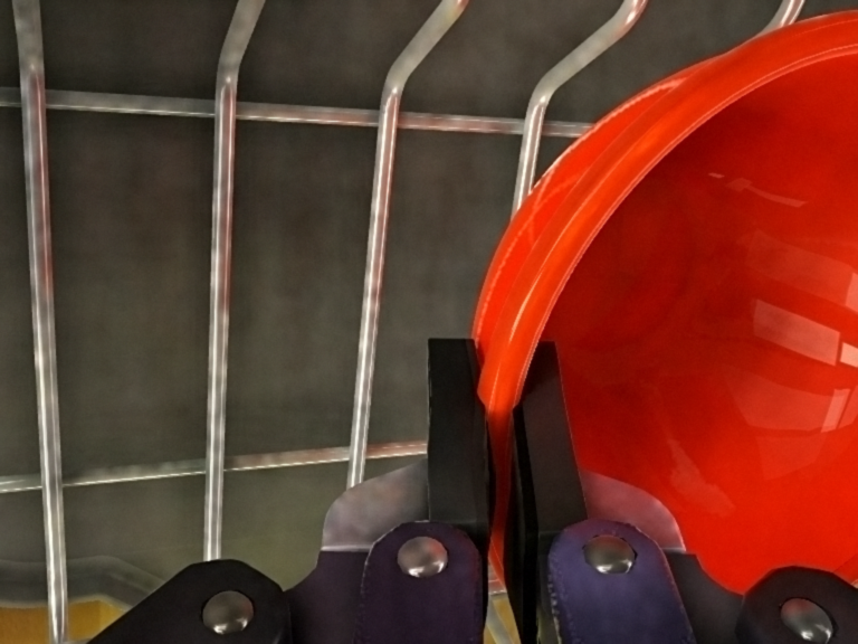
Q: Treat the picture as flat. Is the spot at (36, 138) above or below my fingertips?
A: above
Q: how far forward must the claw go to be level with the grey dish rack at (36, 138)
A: about 31 millimetres
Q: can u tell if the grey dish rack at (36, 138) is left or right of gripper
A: left
